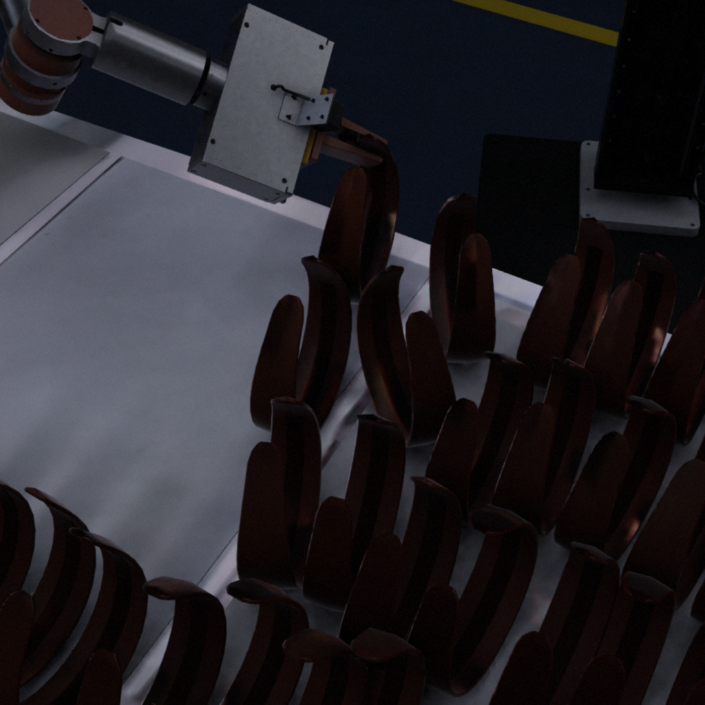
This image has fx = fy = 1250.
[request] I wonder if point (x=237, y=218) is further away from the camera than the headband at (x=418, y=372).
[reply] yes
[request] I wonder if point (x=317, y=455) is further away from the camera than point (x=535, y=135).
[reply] no
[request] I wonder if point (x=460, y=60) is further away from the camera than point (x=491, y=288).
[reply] yes
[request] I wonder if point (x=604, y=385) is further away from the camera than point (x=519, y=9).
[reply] no
